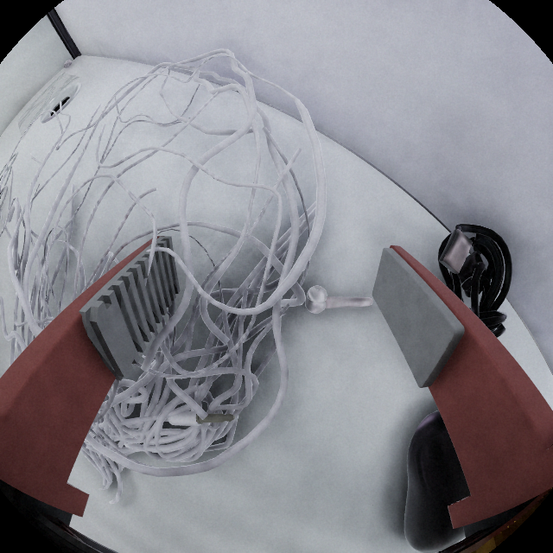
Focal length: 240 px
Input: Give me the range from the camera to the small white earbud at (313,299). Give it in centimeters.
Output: 9.0
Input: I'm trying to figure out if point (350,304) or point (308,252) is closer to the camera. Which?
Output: point (308,252)
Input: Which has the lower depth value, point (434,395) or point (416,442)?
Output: point (434,395)
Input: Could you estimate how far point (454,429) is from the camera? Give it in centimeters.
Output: 3.2
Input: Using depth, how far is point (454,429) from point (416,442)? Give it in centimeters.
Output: 7.0
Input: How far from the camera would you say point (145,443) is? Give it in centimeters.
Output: 7.0
